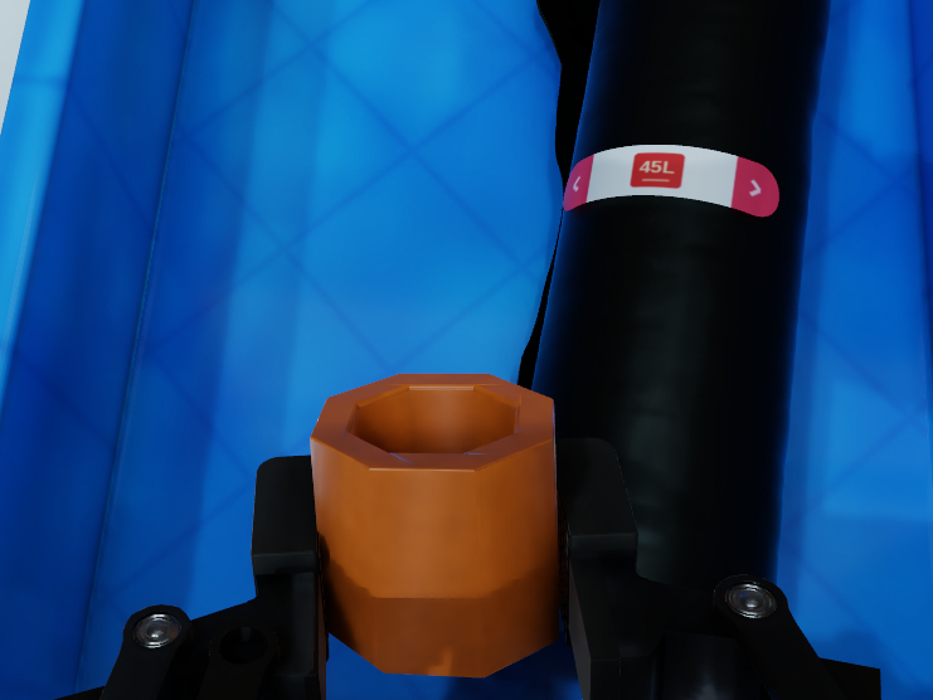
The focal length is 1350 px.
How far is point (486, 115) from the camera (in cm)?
29.4
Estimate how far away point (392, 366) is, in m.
0.274
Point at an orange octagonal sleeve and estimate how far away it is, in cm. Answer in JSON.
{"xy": [442, 601], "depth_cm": 15.1}
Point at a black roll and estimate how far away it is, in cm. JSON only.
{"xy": [712, 288], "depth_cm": 22.9}
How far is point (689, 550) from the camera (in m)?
0.213
